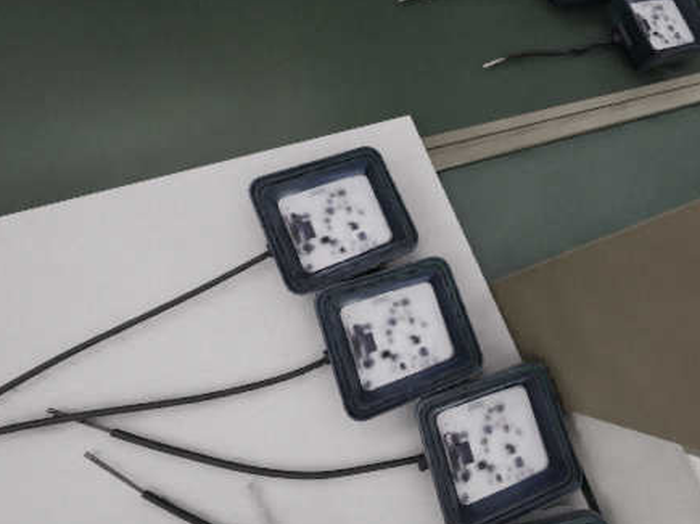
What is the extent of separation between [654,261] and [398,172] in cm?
25.2

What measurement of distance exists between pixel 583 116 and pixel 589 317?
0.303 metres

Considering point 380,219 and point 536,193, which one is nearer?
point 380,219

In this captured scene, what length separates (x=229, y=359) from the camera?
337 mm

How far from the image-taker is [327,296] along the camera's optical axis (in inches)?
12.13

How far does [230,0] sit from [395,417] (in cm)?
46.6

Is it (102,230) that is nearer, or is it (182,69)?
(102,230)

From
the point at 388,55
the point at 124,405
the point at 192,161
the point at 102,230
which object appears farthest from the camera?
the point at 388,55

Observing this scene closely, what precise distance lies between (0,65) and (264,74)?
0.774ft

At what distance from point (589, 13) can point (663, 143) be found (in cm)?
20.2

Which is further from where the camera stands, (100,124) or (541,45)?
(541,45)

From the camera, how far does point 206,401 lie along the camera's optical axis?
0.330 metres

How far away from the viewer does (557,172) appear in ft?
1.295

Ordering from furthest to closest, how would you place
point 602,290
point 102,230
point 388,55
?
1. point 388,55
2. point 102,230
3. point 602,290

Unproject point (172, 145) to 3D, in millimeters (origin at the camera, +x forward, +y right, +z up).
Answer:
(389, -165, 114)

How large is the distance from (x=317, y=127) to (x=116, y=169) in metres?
0.190

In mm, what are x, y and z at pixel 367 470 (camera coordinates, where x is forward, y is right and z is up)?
(314, 18, -171)

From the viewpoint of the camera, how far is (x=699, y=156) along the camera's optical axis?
405 mm

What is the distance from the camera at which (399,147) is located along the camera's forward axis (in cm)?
38.3

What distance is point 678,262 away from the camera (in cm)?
15.2

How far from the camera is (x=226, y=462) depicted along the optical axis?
316mm

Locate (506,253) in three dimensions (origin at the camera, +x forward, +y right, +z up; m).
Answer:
(0.374, 0.168, 0.010)

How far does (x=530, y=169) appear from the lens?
0.395 metres
